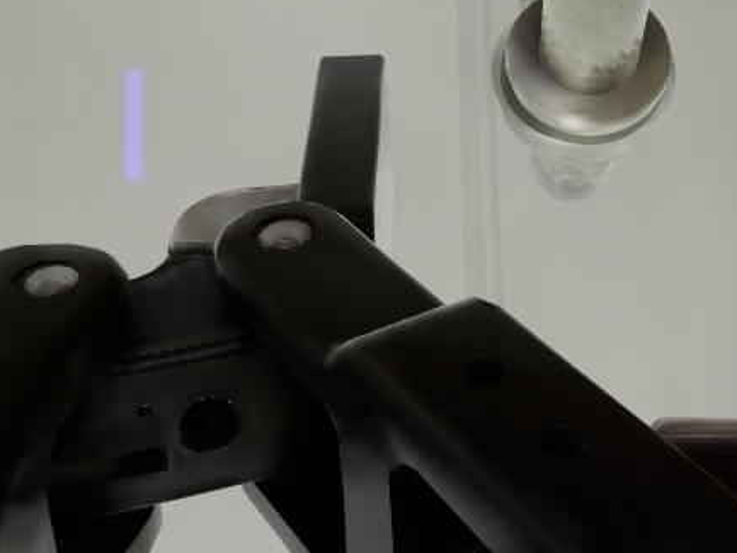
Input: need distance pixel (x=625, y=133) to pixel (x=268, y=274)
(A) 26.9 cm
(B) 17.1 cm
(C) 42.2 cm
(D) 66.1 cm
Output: B
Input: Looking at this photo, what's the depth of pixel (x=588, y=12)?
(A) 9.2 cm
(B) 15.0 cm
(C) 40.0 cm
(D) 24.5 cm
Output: D
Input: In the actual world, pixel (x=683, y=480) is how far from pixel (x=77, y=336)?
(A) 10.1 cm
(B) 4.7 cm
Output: B
